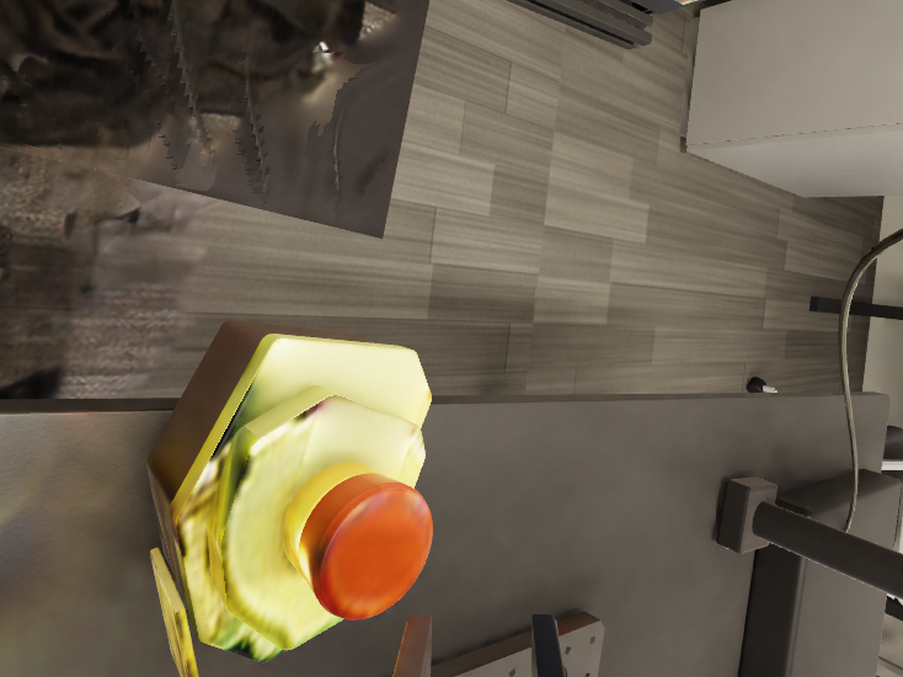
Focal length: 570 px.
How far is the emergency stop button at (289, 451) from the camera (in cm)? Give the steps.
True size: about 10.7 cm
Edge pixels: (288, 326), (291, 649)
Size in pixels = sqrt((291 - 288)^2 + (649 - 326)^2) = 323 px
Distance from the camera = focal length * true size / size in pixels = 570 * 10.7 / 323 = 18.9 cm
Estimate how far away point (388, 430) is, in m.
0.21
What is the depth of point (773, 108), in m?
1.61
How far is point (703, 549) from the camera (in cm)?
53.2
